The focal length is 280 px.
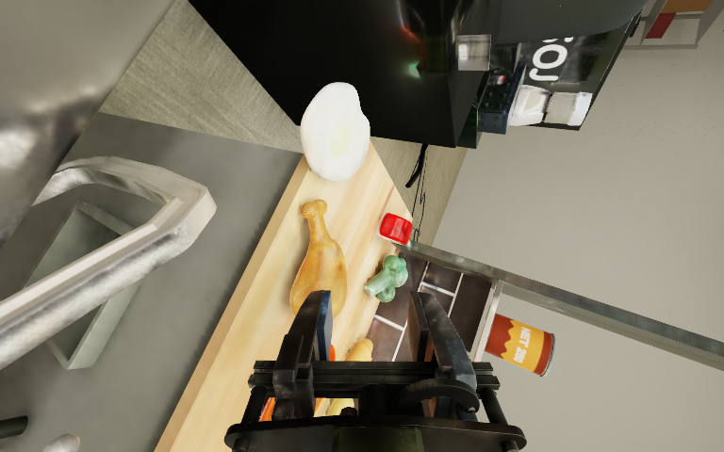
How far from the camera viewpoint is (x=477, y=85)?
0.682 meters

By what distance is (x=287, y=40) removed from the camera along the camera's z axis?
21.68 inches

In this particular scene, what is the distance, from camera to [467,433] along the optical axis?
0.298 feet

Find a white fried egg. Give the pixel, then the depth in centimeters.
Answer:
(326, 135), 17.6 centimeters

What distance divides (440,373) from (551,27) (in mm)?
1307

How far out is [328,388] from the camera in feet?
0.360

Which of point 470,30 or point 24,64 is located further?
point 470,30

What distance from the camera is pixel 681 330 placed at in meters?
0.242

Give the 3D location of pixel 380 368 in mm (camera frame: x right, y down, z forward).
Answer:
(8, 59, 114)

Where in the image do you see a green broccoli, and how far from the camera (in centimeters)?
[386, 283], 31.2 centimeters

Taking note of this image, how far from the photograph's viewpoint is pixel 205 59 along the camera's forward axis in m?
0.618

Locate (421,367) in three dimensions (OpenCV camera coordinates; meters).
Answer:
(0.025, 0.059, 0.114)

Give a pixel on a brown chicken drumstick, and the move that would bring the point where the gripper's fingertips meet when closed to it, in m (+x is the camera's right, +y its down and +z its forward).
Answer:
[327,271], offset (-0.027, -0.014, 0.029)

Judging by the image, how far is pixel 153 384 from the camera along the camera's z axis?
189 mm

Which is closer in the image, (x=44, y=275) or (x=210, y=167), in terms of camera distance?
(x=210, y=167)

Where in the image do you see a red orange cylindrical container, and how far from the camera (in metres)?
(511, 336), 0.275 metres

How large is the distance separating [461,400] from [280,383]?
0.065 meters

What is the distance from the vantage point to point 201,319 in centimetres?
19.3

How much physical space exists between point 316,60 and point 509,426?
0.649 m

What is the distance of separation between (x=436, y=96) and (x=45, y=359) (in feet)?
2.065

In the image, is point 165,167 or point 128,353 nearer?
point 128,353
